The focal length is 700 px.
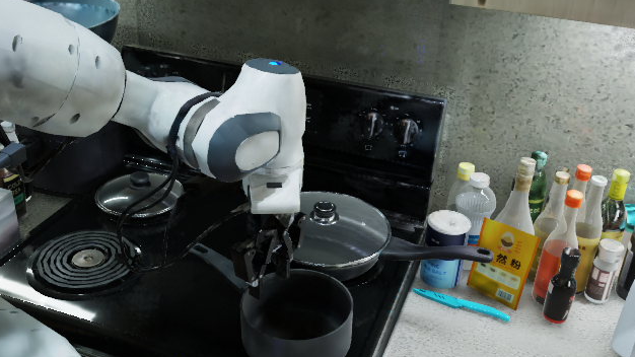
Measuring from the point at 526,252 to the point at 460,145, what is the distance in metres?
0.325

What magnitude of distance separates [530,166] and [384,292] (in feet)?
1.188

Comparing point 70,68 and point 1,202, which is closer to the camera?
point 70,68

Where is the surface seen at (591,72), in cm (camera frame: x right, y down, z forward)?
(54.9, -21.2, 140.6)

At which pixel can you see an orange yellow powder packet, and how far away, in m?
(510, 263), 1.369 m

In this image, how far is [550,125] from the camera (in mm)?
1484

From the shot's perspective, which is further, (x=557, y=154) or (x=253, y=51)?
(x=253, y=51)

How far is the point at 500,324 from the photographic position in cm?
135.0

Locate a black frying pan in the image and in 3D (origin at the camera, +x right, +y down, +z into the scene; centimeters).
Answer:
[415,254], at (18.5, 14.3, 132.7)

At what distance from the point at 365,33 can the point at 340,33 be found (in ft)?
0.192

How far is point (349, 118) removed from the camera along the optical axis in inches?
58.86

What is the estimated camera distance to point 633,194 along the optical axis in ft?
4.888

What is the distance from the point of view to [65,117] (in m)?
0.641

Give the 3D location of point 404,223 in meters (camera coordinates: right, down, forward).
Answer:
(0.190, 0.099, 1.540)

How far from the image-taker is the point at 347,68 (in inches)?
62.38

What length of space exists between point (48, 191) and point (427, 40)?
3.111ft

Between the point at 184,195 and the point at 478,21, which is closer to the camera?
the point at 184,195

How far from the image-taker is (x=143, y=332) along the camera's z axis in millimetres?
1212

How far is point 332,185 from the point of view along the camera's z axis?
158.5cm
